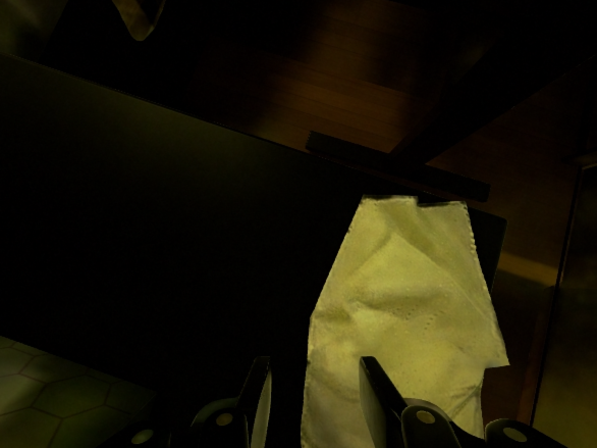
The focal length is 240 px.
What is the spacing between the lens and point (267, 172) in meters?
0.160

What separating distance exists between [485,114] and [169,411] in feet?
1.829

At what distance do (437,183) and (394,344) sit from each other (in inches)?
29.56

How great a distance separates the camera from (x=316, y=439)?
14.4 centimetres

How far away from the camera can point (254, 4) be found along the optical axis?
897mm

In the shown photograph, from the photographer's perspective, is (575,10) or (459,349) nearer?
(459,349)

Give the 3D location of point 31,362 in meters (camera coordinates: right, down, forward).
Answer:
(-0.152, 0.078, 0.140)

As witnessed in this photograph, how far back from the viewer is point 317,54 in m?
0.874

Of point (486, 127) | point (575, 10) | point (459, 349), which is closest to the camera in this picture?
point (459, 349)

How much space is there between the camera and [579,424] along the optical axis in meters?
0.643

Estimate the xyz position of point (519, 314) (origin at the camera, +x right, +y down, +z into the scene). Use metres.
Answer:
(0.721, 0.294, 0.783)

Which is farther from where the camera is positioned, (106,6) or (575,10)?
(106,6)

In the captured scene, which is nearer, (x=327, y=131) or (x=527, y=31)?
(x=527, y=31)

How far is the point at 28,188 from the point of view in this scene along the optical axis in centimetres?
16.2

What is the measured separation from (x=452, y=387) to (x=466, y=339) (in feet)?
0.092

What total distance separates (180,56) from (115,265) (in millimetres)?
1031

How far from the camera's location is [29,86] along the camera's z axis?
16.9 centimetres

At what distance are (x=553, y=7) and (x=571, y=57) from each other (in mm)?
73

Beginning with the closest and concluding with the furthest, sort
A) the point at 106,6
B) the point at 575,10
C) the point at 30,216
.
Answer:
the point at 30,216, the point at 575,10, the point at 106,6

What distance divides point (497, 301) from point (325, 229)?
3.057 ft

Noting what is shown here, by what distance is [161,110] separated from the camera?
16.5cm

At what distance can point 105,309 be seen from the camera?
0.507ft

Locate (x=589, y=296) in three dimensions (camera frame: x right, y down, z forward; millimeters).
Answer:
(854, 210, 700)
